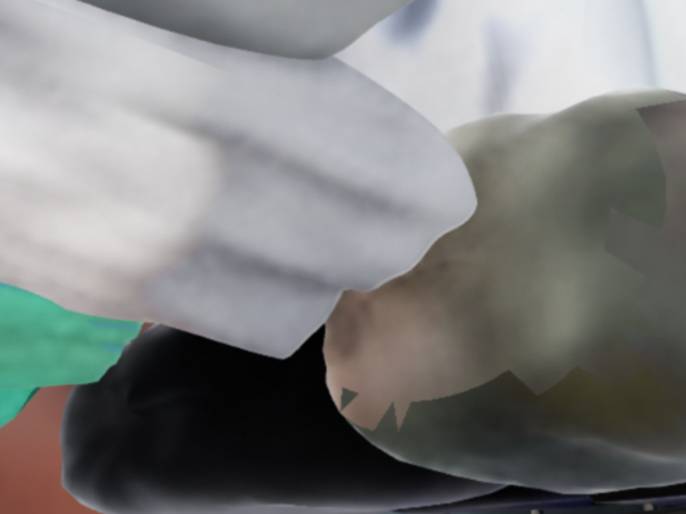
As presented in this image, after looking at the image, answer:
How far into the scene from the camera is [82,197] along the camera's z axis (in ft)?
0.77

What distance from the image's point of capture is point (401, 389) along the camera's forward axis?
36.7 cm

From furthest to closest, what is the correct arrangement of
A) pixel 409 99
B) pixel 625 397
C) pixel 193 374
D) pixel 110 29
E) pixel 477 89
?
pixel 409 99, pixel 477 89, pixel 193 374, pixel 625 397, pixel 110 29

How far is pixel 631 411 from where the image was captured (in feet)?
1.09

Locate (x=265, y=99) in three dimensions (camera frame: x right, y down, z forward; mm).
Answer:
(-22, -45, 227)

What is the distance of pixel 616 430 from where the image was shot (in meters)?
0.34

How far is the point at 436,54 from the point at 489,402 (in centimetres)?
38.2

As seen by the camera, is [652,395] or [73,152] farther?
[652,395]

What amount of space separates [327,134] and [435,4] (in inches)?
17.98

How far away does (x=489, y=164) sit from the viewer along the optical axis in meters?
0.34

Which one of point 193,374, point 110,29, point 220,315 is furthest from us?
point 193,374

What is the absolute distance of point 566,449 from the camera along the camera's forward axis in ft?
1.28

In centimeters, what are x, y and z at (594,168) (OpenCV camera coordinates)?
(9.8, -3.5, 31.5)

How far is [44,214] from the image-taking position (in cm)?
23.7

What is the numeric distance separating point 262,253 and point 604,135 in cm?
14.4

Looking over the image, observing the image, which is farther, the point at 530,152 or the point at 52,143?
the point at 530,152

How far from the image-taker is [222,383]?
0.49 meters

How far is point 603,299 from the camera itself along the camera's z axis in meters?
0.31

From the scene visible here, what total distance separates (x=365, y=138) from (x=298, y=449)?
0.26m

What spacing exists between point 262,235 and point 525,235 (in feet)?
0.38

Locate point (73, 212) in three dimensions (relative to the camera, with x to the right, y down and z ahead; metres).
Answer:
(-0.083, -0.014, 0.239)

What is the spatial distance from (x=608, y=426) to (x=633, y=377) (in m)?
0.03

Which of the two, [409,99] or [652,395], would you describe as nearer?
[652,395]
